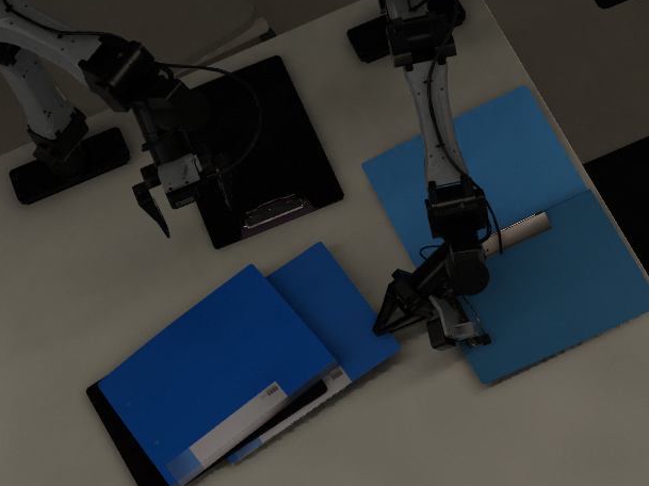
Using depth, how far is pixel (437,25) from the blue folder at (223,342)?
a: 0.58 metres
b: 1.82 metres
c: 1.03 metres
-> a
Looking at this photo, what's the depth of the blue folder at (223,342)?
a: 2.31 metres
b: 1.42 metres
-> a
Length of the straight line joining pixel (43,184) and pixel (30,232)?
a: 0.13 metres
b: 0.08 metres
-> b
